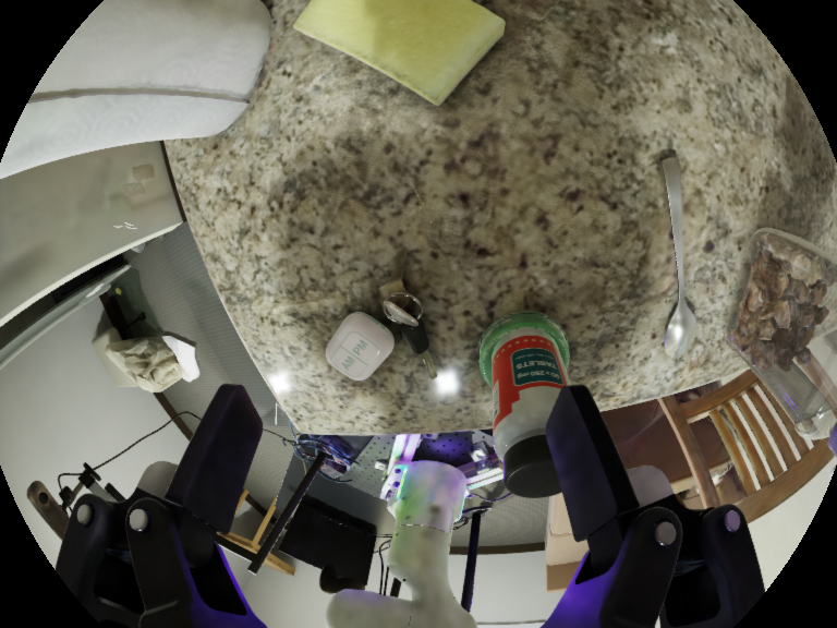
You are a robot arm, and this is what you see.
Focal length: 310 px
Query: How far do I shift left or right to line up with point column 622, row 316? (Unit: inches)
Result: 6.4 inches right
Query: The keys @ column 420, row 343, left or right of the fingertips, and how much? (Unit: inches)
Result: 0.2 inches right
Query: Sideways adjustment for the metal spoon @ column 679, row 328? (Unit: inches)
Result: 8.3 inches right
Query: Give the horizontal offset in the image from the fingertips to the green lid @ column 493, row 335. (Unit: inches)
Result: 2.3 inches right
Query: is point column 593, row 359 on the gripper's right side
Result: Yes
